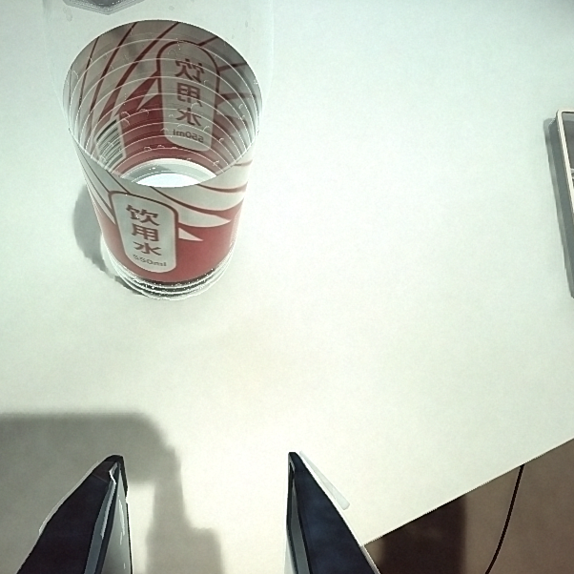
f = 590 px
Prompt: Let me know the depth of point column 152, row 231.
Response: 21.4 centimetres

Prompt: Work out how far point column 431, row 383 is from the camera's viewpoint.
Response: 31.2 centimetres

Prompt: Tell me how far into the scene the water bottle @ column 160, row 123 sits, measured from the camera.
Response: 15.1 centimetres

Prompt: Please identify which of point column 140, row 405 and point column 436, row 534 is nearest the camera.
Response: point column 140, row 405

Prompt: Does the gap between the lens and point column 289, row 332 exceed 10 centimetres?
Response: yes

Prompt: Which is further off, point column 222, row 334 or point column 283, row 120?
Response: point column 283, row 120

